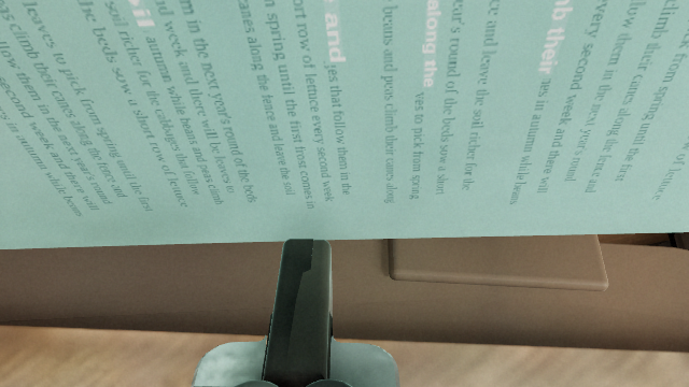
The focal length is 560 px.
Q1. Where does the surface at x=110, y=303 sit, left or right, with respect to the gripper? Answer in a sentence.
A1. Compared with the jaws, the surface at x=110, y=303 is off to the left.

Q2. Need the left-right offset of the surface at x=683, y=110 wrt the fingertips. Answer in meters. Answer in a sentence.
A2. I need to move sideways to line up with the surface at x=683, y=110, and the move is 0.078 meters to the right.

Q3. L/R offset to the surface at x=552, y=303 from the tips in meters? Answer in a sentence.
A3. Lining my fingers up with the surface at x=552, y=303 takes a sideways move of 0.099 meters to the right.

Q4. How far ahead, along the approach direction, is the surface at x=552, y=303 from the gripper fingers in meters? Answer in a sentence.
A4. Depth-wise, along the approach, the surface at x=552, y=303 lies in front of the fingers by 0.075 meters.

